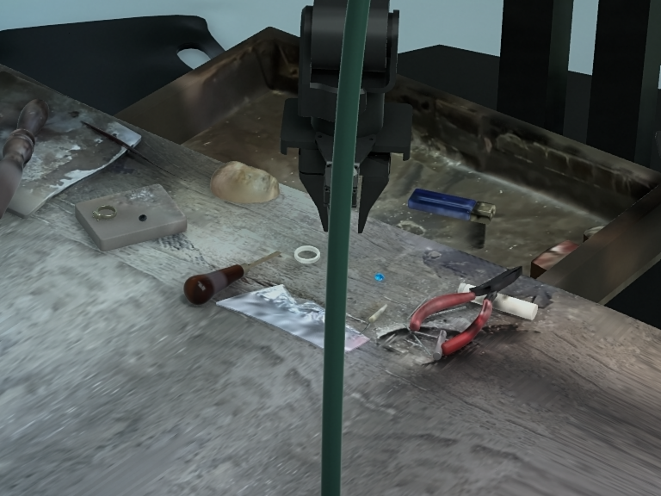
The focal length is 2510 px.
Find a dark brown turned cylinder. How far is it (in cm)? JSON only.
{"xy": [23, 146], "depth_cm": 216.1}
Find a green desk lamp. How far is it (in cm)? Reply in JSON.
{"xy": [355, 50], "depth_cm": 133.8}
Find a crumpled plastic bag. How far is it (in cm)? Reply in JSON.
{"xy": [270, 300], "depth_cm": 202.1}
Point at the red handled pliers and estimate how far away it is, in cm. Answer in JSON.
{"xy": [447, 301], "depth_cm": 200.9}
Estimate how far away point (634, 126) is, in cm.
245.8
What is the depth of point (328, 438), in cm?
146.1
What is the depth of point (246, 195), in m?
2.13
